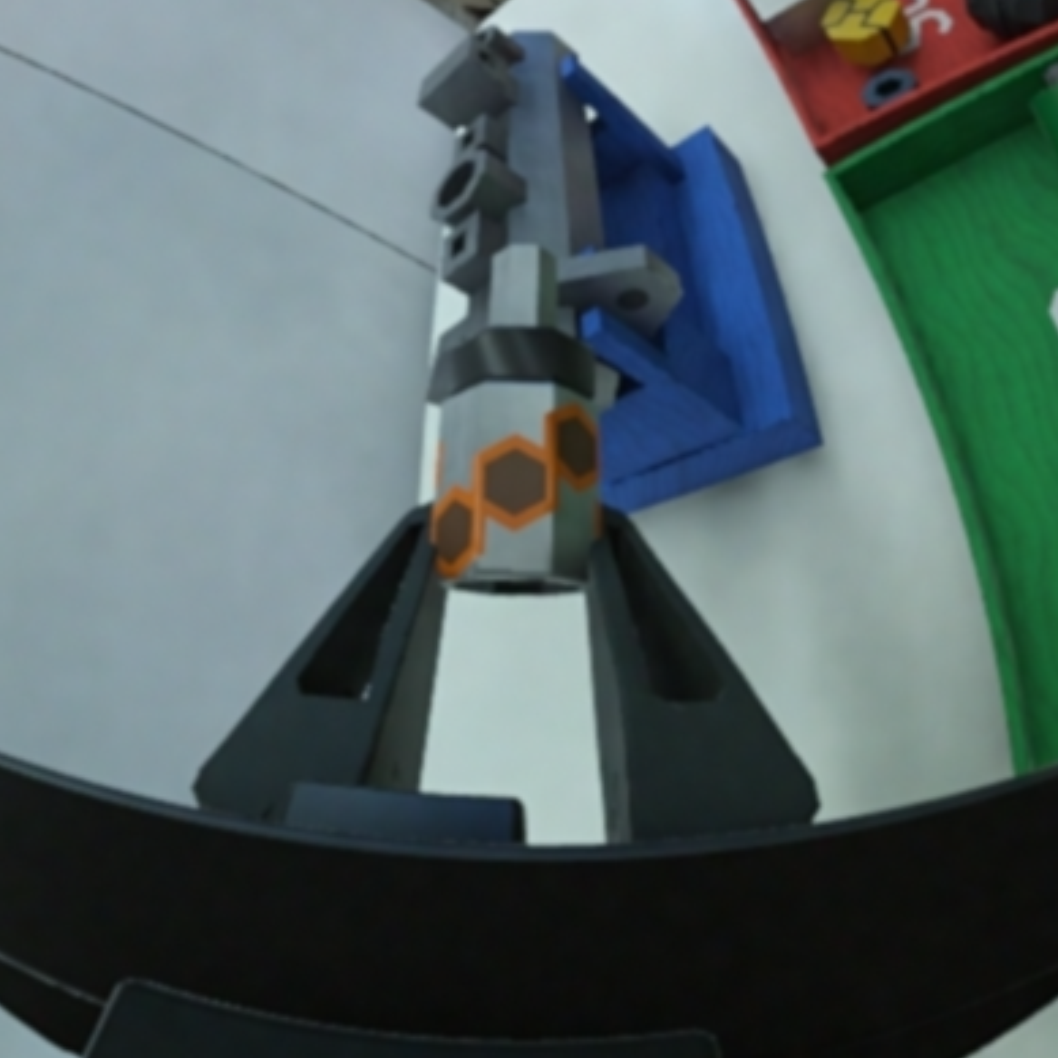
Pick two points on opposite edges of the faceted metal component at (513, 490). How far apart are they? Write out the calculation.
Actual size: about 2.5 cm
Edge pixels: (435, 490), (600, 490)
Size in the image = 600 - 435 = 165 px
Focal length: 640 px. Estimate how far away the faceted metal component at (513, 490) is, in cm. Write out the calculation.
Depth = focal length * actual size / size in the image = 640 * 2.5 / 165 = 9.7 cm
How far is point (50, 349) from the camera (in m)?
0.25
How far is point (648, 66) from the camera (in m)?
0.37
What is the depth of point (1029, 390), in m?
0.16
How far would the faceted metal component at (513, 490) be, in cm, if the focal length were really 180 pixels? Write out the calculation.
Depth = focal length * actual size / size in the image = 180 * 2.5 / 165 = 2.7 cm
